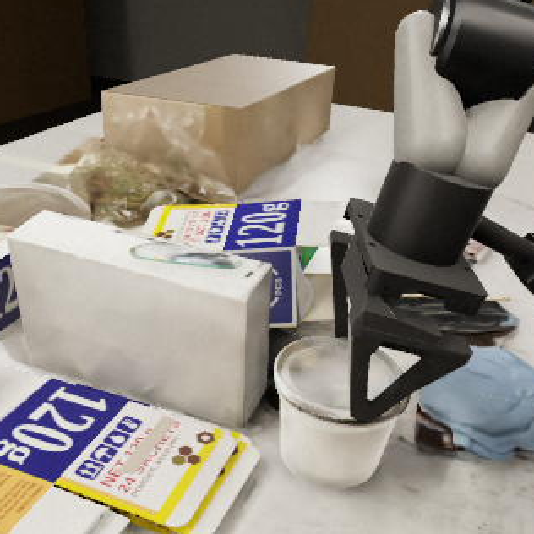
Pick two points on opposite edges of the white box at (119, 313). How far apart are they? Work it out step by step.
True size ~ 21.0 cm
Opposite edges: (15, 288), (268, 349)
Apparent size = sqrt((268 - 15)**2 + (349 - 288)**2) = 260 px
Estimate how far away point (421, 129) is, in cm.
31.3
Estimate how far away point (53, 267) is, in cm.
47.7
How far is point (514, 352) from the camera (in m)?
0.61
